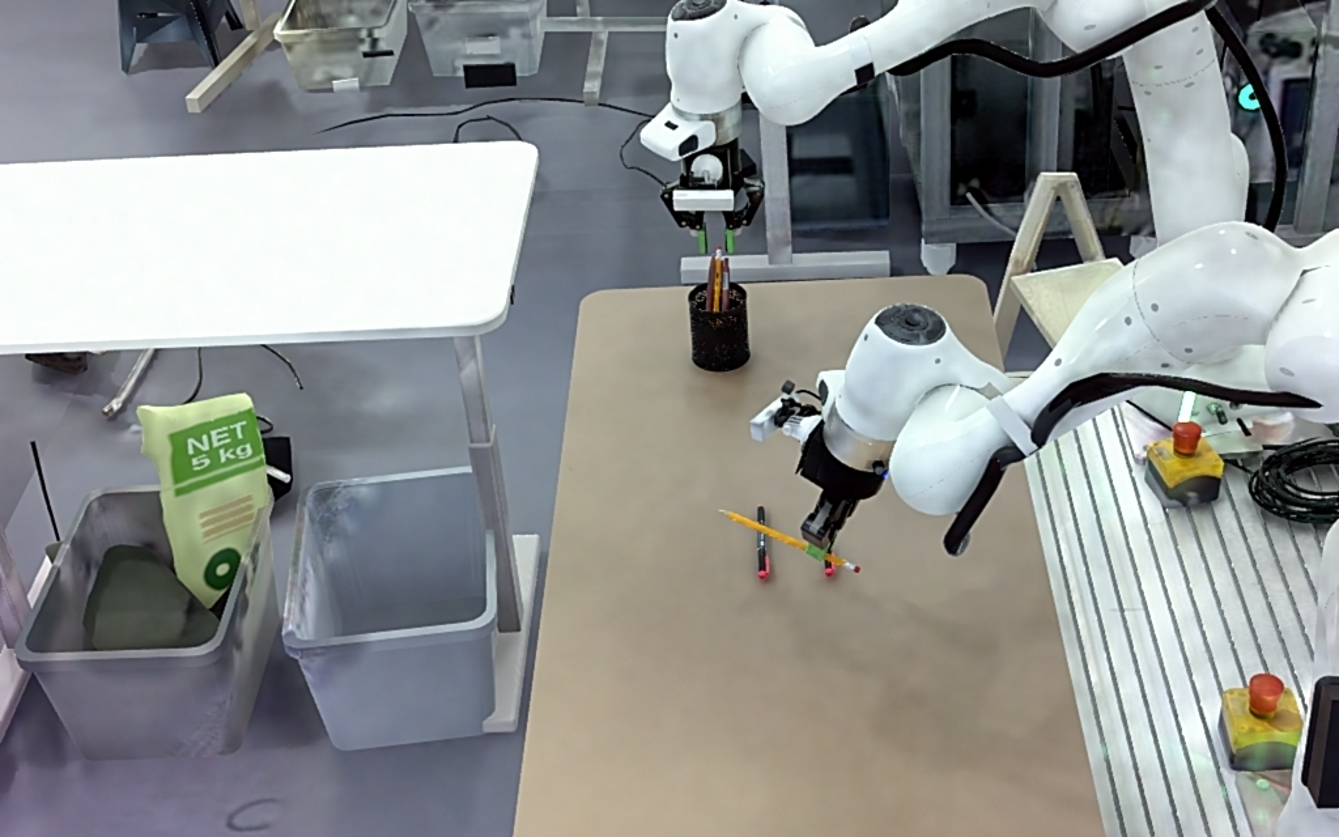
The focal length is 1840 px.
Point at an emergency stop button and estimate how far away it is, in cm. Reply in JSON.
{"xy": [1189, 475], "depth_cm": 242.1}
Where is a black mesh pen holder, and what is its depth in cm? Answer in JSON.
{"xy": [702, 334], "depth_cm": 252.8}
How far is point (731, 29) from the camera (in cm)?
221.1
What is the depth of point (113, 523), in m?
3.486
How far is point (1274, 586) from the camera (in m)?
2.312
